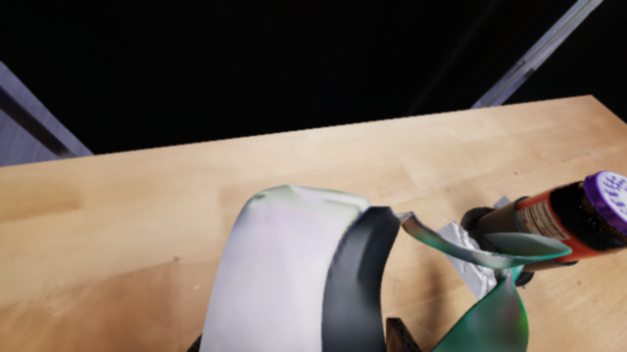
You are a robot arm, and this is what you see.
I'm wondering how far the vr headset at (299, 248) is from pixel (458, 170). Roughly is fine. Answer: approx 34 cm
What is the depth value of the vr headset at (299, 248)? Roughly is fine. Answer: That's 12 cm.
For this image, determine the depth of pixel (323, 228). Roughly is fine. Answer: Maybe 14 cm.
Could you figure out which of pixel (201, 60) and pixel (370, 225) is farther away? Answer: Pixel (201, 60) is more distant.
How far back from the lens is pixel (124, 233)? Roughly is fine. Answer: That's 23 cm.
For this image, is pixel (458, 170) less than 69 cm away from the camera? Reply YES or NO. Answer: YES.
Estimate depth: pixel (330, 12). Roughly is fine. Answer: Depth: 43 cm.
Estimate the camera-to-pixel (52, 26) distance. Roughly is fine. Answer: About 35 cm.
